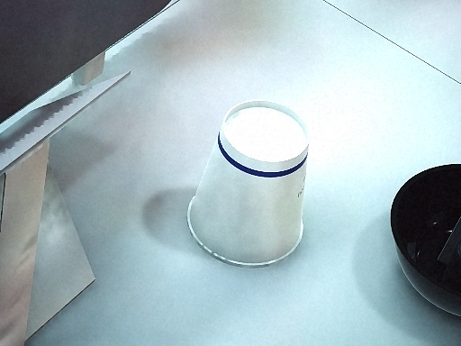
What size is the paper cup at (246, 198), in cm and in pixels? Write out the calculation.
Actual size ~ 10.9 cm
Edges: (239, 267), (258, 99)
Apparent size = sqrt((258 - 239)**2 + (267 - 99)**2) = 169 px
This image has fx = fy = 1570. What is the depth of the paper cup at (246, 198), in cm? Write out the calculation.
Distance = focal length * actual size / apparent size = 1570 * 10.9 / 169 = 101.3 cm
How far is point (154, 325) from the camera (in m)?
0.97
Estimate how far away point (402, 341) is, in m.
0.99
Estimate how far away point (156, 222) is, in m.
1.03
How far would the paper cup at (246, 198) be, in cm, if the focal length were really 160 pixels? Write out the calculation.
Distance = focal length * actual size / apparent size = 160 * 10.9 / 169 = 10.3 cm
